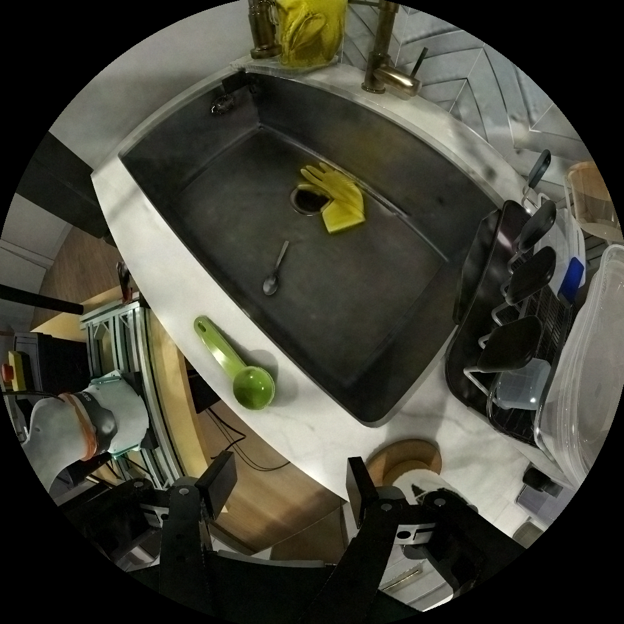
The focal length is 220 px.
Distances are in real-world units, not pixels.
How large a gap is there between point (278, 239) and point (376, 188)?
272 mm

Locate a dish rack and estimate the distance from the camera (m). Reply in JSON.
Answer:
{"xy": [512, 326], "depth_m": 0.098}

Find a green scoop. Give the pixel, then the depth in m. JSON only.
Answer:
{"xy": [250, 392], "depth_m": 0.204}

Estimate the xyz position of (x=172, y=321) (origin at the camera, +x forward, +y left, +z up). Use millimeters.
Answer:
(217, 160, -11)

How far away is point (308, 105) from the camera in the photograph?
35.3cm

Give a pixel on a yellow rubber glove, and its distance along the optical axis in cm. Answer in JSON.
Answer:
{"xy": [339, 189], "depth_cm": 48.0}

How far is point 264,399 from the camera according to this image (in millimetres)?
199

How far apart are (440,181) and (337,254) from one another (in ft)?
0.890

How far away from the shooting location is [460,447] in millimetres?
193

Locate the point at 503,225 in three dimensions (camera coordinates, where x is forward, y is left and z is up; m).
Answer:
(0.220, -0.282, 0.127)

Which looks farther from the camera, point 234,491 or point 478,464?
point 234,491

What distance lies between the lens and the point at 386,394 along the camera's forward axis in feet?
0.862

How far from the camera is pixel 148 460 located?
32.6 centimetres

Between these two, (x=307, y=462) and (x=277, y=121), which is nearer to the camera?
(x=307, y=462)

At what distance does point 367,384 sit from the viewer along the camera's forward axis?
0.352 m

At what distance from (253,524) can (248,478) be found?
1.528ft

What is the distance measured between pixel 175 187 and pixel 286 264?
0.434 metres

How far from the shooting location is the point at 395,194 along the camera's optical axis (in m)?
0.438

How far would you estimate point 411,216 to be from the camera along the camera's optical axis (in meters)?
0.460

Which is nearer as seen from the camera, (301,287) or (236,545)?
(301,287)
